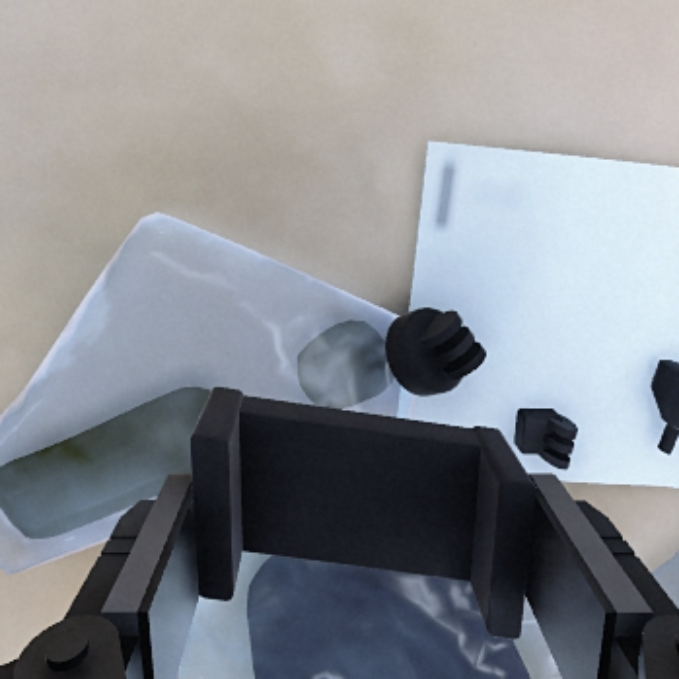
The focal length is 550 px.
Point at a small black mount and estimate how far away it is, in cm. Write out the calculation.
Pixel: (536, 440)
Edge pixels: (539, 455), (550, 408)
Apparent size = sqrt((550 - 539)**2 + (455 - 408)**2) = 48 px
True size ~ 1.6 cm
Depth = focal length * true size / apparent size = 550 * 1.6 / 48 = 18.3 cm
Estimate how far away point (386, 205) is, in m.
0.180
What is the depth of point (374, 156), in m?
0.177
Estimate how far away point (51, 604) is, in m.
0.206
